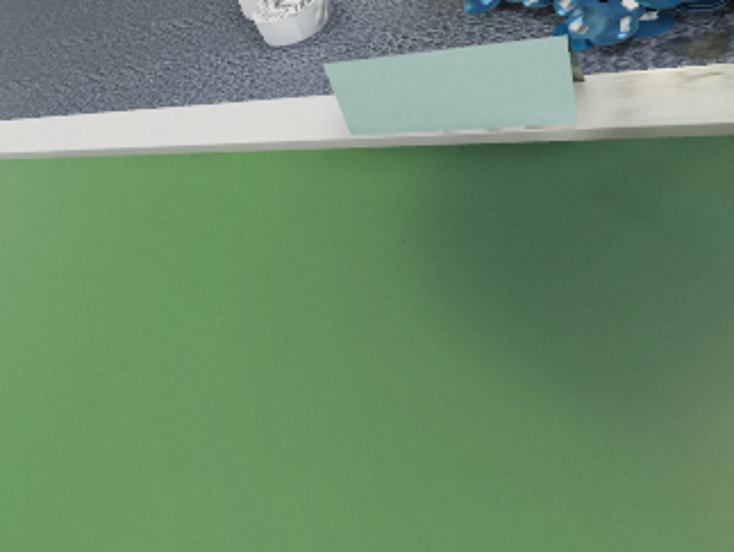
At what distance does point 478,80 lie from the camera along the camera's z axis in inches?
15.52

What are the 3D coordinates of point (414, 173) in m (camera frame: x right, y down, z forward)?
(0.032, -0.072, 0.433)

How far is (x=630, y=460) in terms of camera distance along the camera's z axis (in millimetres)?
279

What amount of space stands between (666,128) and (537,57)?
0.086m

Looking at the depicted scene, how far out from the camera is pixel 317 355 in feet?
1.204

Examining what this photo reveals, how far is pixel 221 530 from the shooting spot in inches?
12.70

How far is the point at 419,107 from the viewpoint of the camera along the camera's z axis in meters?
0.427

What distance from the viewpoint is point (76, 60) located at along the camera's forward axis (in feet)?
2.487

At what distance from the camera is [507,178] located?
1.315 ft

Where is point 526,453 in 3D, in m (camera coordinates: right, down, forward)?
(0.070, 0.076, 0.295)

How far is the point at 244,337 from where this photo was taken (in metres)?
0.394

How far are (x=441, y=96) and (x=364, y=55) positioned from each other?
15.2cm

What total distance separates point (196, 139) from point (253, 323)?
216mm

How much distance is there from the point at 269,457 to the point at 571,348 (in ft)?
0.524

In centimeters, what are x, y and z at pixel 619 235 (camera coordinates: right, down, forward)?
(13.6, -2.4, 34.7)

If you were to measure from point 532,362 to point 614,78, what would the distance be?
20.9cm

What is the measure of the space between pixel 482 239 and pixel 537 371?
3.61 inches

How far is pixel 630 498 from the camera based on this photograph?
0.270 meters
